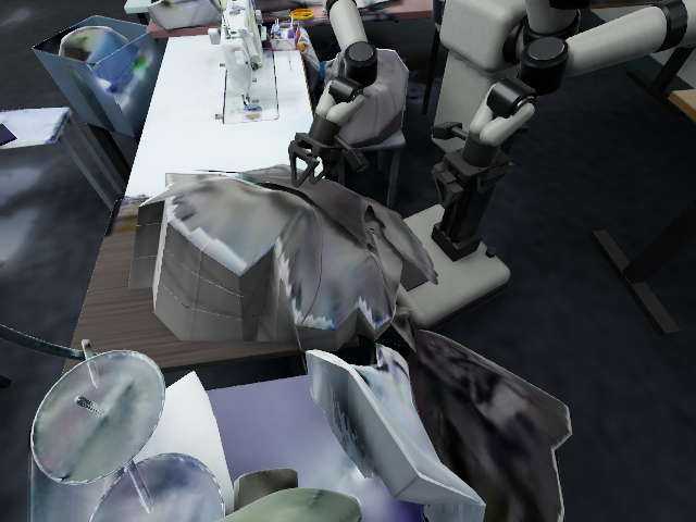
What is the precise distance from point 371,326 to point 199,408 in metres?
0.34

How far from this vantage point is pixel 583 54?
0.53 meters

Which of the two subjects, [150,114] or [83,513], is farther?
[150,114]

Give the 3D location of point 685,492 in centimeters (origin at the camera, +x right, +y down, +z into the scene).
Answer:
(109.9, 75.2, 121.5)

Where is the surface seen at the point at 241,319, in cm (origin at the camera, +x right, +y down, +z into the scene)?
(-20.6, 11.3, 72.4)

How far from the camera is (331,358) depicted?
1.539 feet

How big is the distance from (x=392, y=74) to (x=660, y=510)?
6.037 ft

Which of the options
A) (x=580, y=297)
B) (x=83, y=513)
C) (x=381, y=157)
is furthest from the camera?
(x=381, y=157)

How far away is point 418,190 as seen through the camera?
2.05 meters

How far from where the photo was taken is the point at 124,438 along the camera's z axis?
18.83 inches

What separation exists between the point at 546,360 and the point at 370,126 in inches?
46.52

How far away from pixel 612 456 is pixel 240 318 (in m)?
1.36

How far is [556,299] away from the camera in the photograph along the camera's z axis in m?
1.64

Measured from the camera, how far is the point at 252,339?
0.76 meters

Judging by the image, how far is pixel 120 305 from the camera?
2.671 ft

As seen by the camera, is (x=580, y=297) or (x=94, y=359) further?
(x=580, y=297)

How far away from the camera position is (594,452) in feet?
4.21
